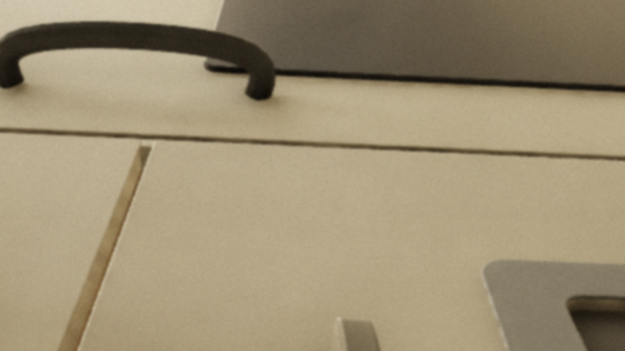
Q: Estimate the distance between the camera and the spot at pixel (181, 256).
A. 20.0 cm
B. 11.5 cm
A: A.
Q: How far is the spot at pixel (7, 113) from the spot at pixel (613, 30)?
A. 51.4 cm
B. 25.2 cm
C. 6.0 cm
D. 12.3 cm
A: B.
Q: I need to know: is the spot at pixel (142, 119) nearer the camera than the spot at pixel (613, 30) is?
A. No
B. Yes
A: B.
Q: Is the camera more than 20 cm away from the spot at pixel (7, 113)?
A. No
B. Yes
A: B.
